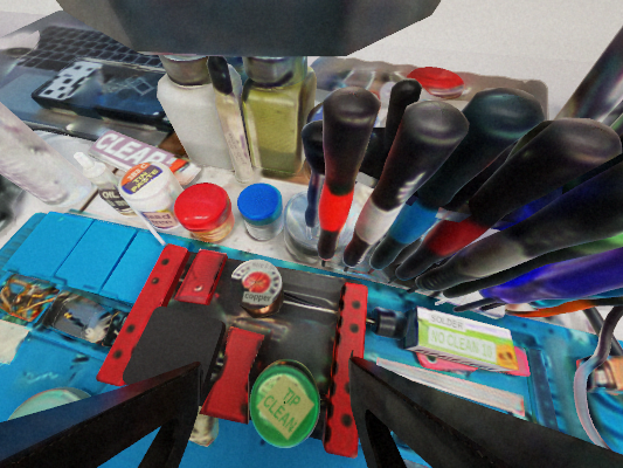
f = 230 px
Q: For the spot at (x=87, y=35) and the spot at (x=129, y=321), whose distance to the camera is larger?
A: spot at (x=87, y=35)
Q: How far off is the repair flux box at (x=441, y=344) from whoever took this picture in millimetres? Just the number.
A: 126
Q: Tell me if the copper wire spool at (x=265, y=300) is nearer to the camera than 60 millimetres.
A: no
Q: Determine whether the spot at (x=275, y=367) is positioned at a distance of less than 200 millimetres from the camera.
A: yes
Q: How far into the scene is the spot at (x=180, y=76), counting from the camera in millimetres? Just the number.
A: 143
